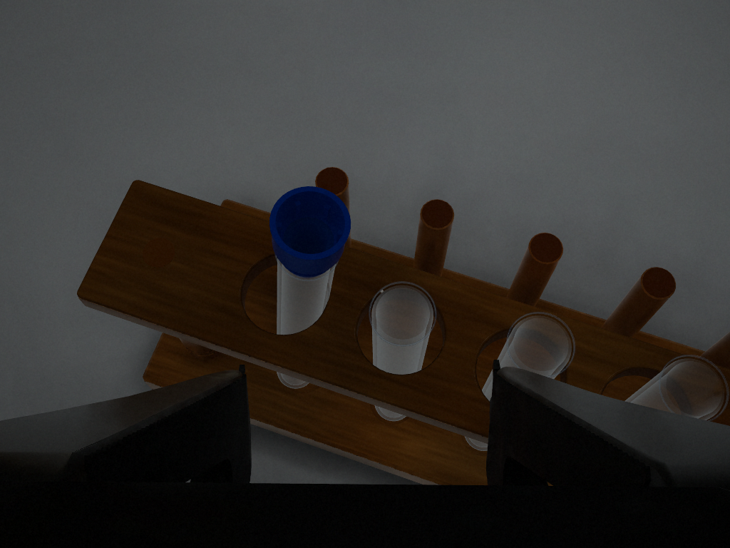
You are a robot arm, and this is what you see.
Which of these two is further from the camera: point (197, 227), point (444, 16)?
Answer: point (444, 16)
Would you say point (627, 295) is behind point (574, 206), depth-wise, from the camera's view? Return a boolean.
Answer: false
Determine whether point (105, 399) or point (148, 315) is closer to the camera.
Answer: point (148, 315)
